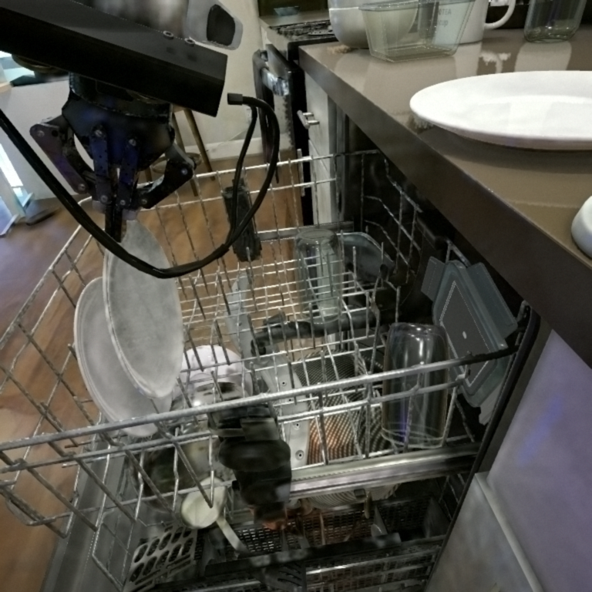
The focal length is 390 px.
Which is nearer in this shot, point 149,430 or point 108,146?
point 108,146

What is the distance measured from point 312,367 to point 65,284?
1631 mm

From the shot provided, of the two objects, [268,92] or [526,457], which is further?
[268,92]

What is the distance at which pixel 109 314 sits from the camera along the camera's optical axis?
0.339m

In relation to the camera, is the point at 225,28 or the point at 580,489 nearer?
the point at 580,489

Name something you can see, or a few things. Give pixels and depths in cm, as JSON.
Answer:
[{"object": "white plate", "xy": [537, 99], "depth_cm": 32.6}]

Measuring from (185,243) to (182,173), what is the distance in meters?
1.841

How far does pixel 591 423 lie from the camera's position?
0.183 m

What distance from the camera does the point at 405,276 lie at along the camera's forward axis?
92.1cm

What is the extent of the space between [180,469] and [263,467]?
0.345 meters

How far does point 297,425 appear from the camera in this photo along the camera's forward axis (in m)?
0.503

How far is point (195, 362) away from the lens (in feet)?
2.774

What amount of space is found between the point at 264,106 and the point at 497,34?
2.488 feet

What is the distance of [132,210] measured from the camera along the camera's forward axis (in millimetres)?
358

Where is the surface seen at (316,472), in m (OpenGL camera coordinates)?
(0.020, -0.170, -0.371)

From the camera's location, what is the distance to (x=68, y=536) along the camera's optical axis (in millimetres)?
744

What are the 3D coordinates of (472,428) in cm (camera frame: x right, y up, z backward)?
(40.5, -30.3, -88.5)

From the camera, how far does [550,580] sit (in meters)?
0.233
